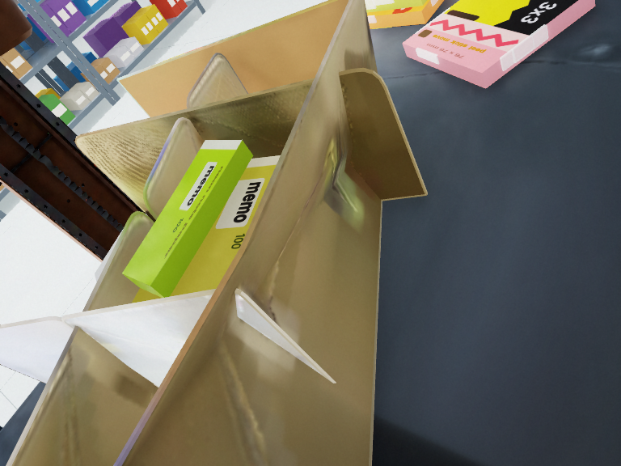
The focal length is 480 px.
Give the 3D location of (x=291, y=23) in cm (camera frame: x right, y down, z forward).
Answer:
(-1.0, -11.0, 25.2)

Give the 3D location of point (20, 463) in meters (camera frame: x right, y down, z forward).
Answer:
(-0.092, 0.073, 0.151)

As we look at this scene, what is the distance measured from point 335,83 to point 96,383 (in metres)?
0.150

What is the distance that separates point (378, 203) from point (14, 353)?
0.594 ft

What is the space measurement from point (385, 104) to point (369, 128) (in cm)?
1.4

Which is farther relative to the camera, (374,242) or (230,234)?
(374,242)

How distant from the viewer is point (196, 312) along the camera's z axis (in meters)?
0.147

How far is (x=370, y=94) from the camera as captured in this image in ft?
0.665

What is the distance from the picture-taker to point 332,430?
0.157 meters

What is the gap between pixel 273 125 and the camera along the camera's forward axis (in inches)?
9.08

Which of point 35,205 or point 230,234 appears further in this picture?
point 35,205

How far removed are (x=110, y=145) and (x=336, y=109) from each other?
148 millimetres

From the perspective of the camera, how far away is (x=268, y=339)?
0.150m

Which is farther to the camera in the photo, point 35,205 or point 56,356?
point 35,205

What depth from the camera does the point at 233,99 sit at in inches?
8.92

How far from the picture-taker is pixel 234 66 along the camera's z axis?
0.284 meters

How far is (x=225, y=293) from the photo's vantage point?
0.414ft
